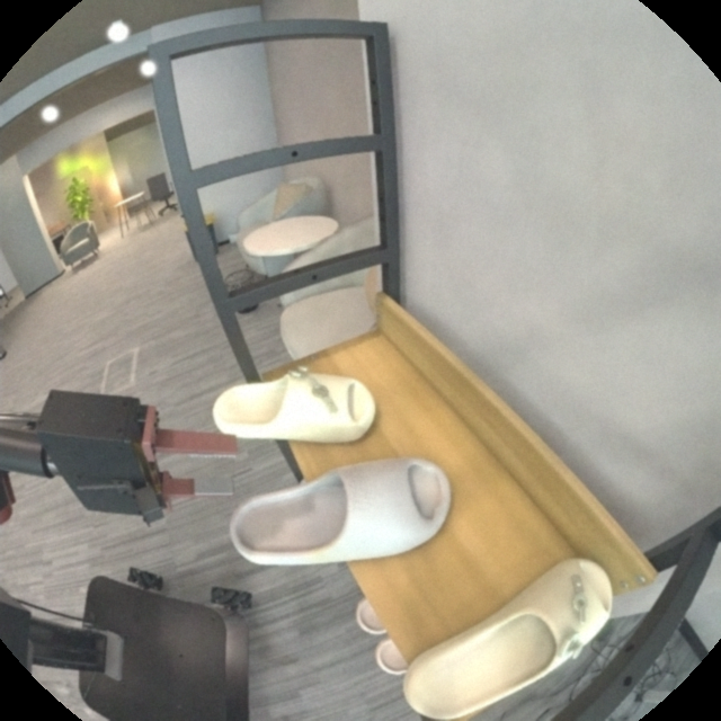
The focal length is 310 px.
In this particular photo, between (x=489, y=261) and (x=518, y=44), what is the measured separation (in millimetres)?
252

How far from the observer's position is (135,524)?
1.078m

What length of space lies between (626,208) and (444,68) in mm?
253

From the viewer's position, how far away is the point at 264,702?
57.9 centimetres

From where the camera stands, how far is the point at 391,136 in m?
0.359

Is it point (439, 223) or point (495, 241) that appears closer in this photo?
point (495, 241)

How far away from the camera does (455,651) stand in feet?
0.653

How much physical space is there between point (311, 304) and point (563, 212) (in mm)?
1303

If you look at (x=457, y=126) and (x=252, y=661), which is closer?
(x=457, y=126)

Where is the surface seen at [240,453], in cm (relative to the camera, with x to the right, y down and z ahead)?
(-57.1, 44.3, 137.6)

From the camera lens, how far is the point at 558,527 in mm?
294

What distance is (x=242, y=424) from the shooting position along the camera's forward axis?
1.386 feet

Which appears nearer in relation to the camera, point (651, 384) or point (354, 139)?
point (651, 384)

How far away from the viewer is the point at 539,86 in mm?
168

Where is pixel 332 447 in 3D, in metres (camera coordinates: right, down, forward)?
(-0.038, 0.121, 0.421)

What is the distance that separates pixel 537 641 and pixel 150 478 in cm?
40.6

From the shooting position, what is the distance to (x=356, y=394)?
45.1 cm
